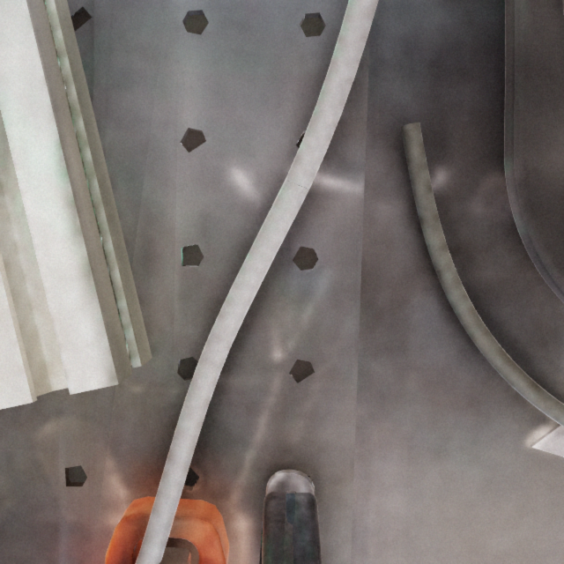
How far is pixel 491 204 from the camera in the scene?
137mm

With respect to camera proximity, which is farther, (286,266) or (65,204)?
(286,266)

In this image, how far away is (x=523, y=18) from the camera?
0.126 metres

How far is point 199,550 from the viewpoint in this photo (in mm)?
119

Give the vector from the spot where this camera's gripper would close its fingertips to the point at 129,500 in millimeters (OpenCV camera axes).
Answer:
(-37, 0, 9)

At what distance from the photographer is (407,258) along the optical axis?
0.450ft

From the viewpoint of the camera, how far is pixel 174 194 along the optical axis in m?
0.124

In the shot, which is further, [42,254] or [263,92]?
[263,92]

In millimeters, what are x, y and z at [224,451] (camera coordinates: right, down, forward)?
(-13, 38, 127)

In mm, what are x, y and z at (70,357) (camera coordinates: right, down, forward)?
(-38, 13, 100)

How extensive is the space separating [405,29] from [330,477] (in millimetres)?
106

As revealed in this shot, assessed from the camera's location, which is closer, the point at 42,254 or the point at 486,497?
the point at 42,254

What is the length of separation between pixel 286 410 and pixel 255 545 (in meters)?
0.032

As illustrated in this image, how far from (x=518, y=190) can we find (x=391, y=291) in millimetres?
37

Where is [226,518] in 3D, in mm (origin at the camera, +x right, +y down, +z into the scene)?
(-13, 54, 128)

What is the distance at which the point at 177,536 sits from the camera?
0.119 meters

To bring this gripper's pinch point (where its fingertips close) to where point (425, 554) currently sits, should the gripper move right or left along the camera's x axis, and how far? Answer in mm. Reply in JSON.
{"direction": "right", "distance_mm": 34}

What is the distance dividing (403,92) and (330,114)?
0.147ft

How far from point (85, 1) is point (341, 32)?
0.061 m

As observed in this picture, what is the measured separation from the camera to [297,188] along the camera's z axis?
0.334 ft

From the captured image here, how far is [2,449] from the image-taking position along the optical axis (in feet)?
0.418

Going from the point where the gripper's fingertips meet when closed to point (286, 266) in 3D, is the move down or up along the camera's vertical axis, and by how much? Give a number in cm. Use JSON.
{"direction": "up", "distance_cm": 5.3}

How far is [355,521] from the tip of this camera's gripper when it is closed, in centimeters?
2.9

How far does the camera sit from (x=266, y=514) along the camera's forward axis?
0.109 metres

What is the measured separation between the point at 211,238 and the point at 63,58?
0.047 meters
